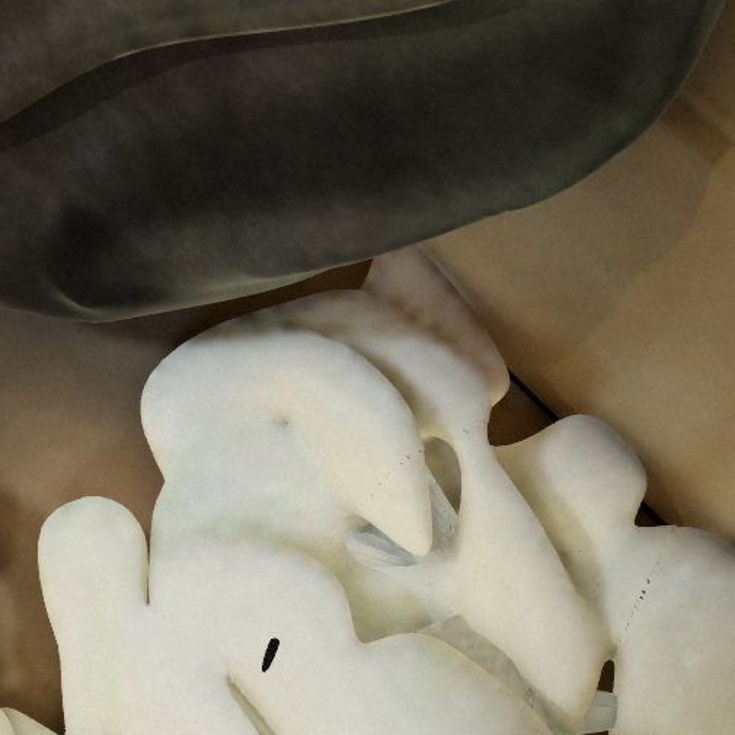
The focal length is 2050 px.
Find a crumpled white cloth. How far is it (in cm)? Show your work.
Location: (182, 676)
Endpoints: (62, 697), (356, 594)
Apparent span = √((356 - 62)² + (697 - 594)²) = 312 px
Real span ≈ 11.4 cm
Distance = focal length × real span / apparent span = 2050 × 11.4 / 312 = 74.9 cm
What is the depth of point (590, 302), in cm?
72.7
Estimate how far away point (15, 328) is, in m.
0.836
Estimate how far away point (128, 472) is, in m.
0.816
